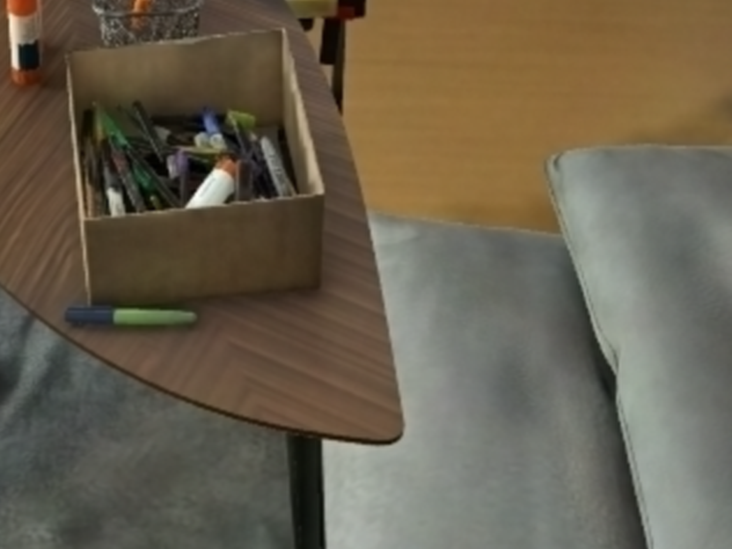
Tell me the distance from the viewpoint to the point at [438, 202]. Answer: The camera is 3.68 m from the point at [438, 202].
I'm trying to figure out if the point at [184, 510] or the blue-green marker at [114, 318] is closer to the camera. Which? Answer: The blue-green marker at [114, 318] is nearer.
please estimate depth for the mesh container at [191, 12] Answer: Depth: 2.19 m.
